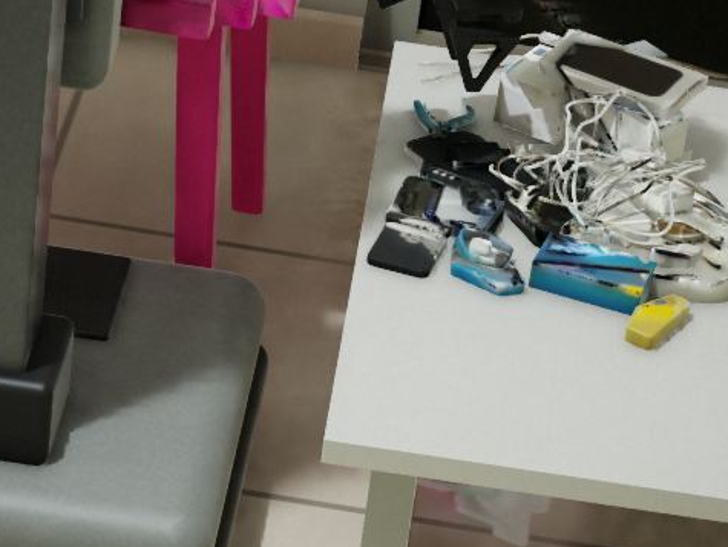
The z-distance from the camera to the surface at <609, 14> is 4.0 metres.
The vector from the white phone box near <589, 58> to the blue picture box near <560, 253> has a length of 0.3 metres.
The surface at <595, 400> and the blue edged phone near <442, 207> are 0.3 metres apart.
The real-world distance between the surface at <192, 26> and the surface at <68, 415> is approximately 0.4 metres.
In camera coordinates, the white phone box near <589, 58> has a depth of 3.3 metres.
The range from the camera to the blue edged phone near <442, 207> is 3.2 metres.
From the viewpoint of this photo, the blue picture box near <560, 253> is 3.1 metres away.
